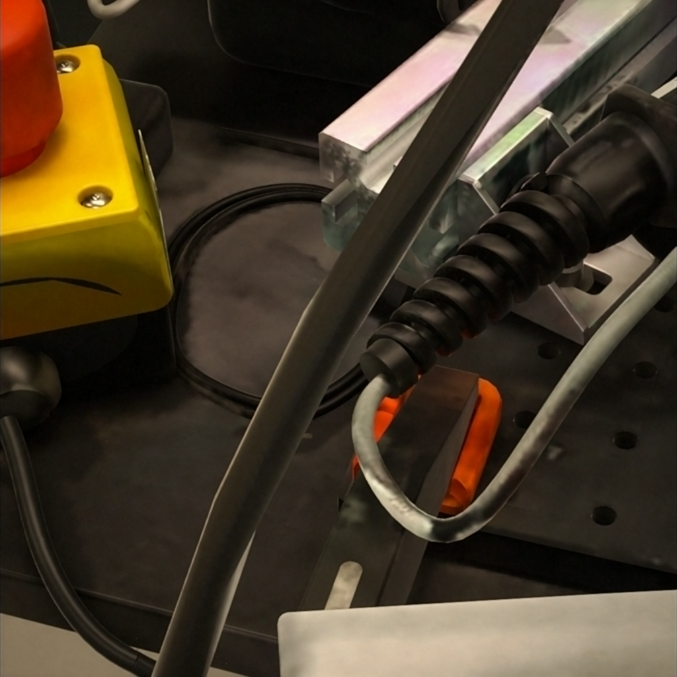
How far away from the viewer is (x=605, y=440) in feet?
1.601

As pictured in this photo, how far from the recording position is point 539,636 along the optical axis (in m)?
0.228

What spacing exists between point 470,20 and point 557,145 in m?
0.050

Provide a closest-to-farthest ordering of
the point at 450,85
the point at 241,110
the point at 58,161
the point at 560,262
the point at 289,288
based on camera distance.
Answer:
1. the point at 450,85
2. the point at 560,262
3. the point at 58,161
4. the point at 289,288
5. the point at 241,110

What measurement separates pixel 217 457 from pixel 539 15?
335mm

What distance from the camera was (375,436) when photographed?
0.476 m

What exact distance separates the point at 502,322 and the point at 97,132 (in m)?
0.117

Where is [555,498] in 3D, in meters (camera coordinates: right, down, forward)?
(0.052, 0.039, 0.475)

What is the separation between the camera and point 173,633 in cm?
20.7

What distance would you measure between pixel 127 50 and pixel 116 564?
0.693 feet

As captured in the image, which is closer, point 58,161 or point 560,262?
point 560,262

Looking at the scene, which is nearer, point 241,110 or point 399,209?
point 399,209

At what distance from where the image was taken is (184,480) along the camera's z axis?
49.8cm

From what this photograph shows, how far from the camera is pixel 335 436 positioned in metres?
0.507

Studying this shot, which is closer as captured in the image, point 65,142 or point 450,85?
point 450,85

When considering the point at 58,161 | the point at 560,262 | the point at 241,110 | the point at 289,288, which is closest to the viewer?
the point at 560,262

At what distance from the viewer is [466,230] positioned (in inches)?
20.05

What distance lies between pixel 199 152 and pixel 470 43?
0.320 ft

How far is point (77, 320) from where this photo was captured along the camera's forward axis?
0.496 m

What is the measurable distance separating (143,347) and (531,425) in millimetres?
157

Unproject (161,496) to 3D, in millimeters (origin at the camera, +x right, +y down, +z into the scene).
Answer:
(-44, 40, 494)

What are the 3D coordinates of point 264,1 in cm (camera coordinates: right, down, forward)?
(-2.2, -10.1, 59.0)

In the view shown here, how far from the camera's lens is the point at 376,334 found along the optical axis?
1.450ft
